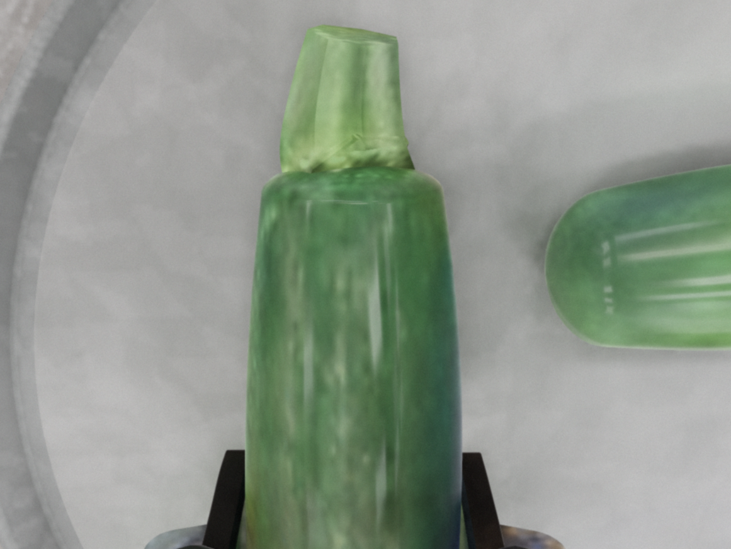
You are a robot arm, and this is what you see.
how far away is the zucchini @ (358, 329) from the camera in this shot
Answer in millimetres.
About 140 mm

Determine whether the surface at (23, 369) is located at a distance greater than 400 mm from the camera. Yes or no?
No

please estimate depth for the surface at (237, 464)
Answer in millimetres.
About 182 mm

Estimate, in the real 3D scene, the distance from the zucchini @ (358, 329) to the surface at (23, 369). Answer in millimetres.
About 105 mm

I want to know how far the surface at (65, 189) is from the camera. Answer in millimetres.
About 190 mm

Is the camera more than 300 mm away from the surface at (268, 196)? Yes or no?
No

